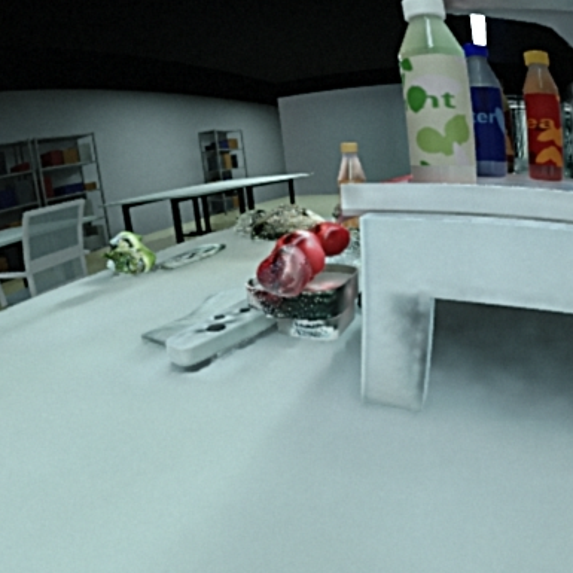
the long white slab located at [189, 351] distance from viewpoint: 41 centimetres
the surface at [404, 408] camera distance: 33 centimetres
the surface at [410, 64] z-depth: 35 centimetres
